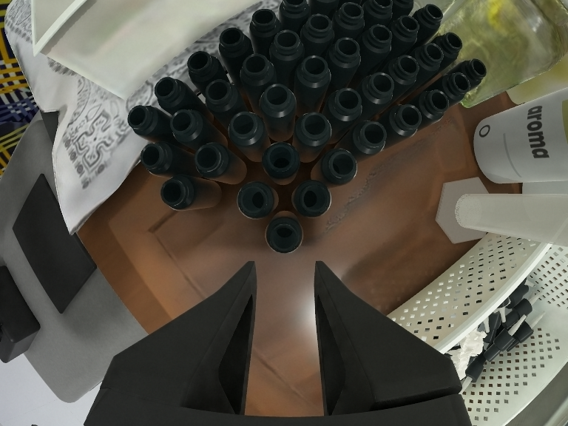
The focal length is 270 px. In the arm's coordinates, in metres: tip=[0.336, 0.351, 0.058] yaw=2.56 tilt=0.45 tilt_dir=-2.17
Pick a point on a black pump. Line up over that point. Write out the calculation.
Black pump: pixel (513, 315)
Where the gripper would land: (286, 244)
Offset right in the picture ≈ 0.197 m
Offset up in the picture ≈ -0.067 m
Picture right, in the arm's axes = (cos(yaw), sin(yaw)) = (cos(2.56), sin(2.56)) = (-0.836, 0.549)
Picture up, in the arm's axes = (-sin(yaw), cos(yaw)) = (-0.549, -0.836)
Move = offset right × picture right + offset up × picture up = 0.197 × (-0.836, 0.549) + (-0.067) × (-0.549, -0.836) = (-0.128, 0.164) m
Target = tip + move = (0.336, 0.351) + (-0.128, 0.164) = (0.208, 0.515) m
Length of the move = √((-0.128)² + 0.164²) = 0.208 m
Lined up to begin with (within 0.02 m)? 0.208 ≥ 0.02, so no
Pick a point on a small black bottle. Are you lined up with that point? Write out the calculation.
Small black bottle: pixel (283, 225)
Where the gripper would land: (286, 244)
Offset right in the picture ≈ -0.001 m
Offset up in the picture ≈ 0.020 m
Picture right, in the arm's axes = (cos(yaw), sin(yaw)) = (cos(2.56), sin(2.56)) = (-0.836, 0.549)
Picture up, in the arm's axes = (-sin(yaw), cos(yaw)) = (-0.549, -0.836)
Move = offset right × picture right + offset up × picture up = -0.001 × (-0.836, 0.549) + 0.020 × (-0.549, -0.836) = (-0.010, -0.017) m
Target = tip + move = (0.336, 0.351) + (-0.010, -0.017) = (0.326, 0.334) m
Length of the move = √((-0.010)² + (-0.017)²) = 0.01972 m
Lined up (within 0.02 m)? 0.01972 < 0.02, so yes
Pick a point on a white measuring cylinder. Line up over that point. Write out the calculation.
White measuring cylinder: pixel (475, 217)
Where the gripper would land: (286, 244)
Offset right in the picture ≈ 0.130 m
Offset up in the picture ≈ 0.019 m
Picture right, in the arm's axes = (cos(yaw), sin(yaw)) = (cos(2.56), sin(2.56)) = (-0.836, 0.549)
Picture up, in the arm's axes = (-sin(yaw), cos(yaw)) = (-0.549, -0.836)
Move = offset right × picture right + offset up × picture up = 0.130 × (-0.836, 0.549) + 0.019 × (-0.549, -0.836) = (-0.119, 0.055) m
Target = tip + move = (0.336, 0.351) + (-0.119, 0.055) = (0.217, 0.406) m
Length of the move = √((-0.119)² + 0.055²) = 0.131 m
Lined up to begin with (within 0.02 m)? 0.131 ≥ 0.02, so no
